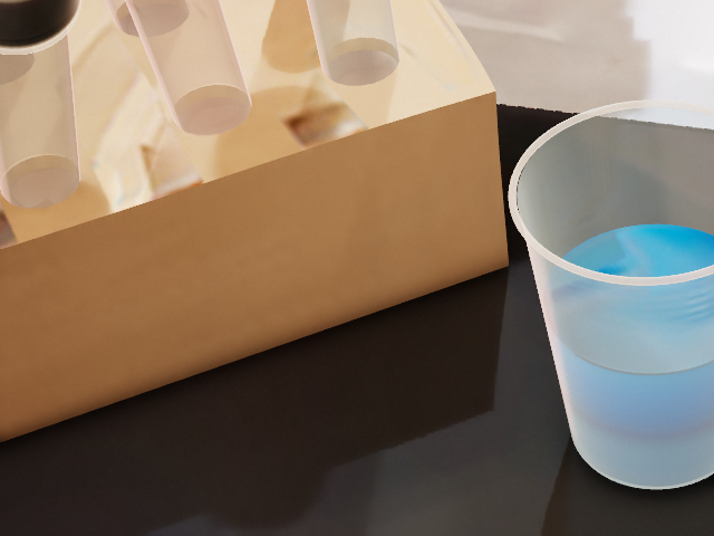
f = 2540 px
the spot at column 304, row 242 depth: 70.6 centimetres
depth to the spot at column 183, row 441: 70.8 centimetres
farther item, the spot at column 266, row 460 vs the spot at column 586, row 6: the spot at column 586, row 6
larger camera distance the spot at column 676, row 66 or the clear tube at column 170, row 40: the spot at column 676, row 66
measured depth of the spot at column 16, row 392: 70.3 centimetres
lens-to-spot at column 61, row 27 distance: 60.0 centimetres
